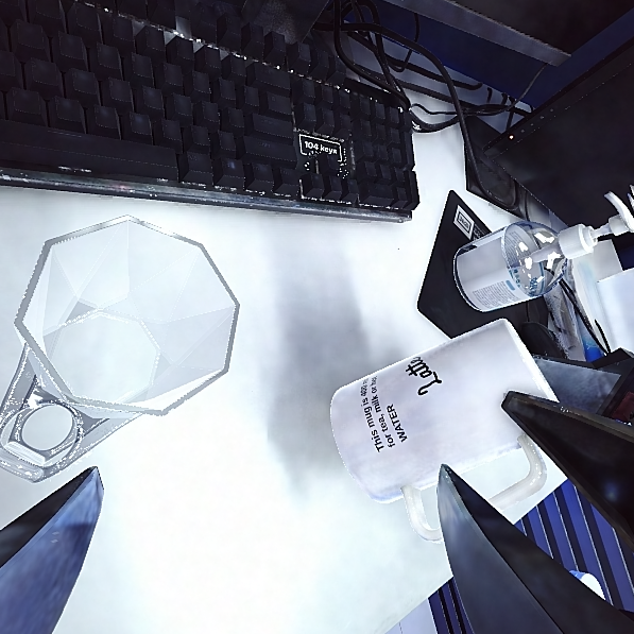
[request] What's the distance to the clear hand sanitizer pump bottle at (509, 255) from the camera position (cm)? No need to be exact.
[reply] Close to 41 centimeters.
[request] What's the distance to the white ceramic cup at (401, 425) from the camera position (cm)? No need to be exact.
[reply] Close to 23 centimeters.
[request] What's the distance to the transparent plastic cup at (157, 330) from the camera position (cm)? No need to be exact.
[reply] Close to 25 centimeters.
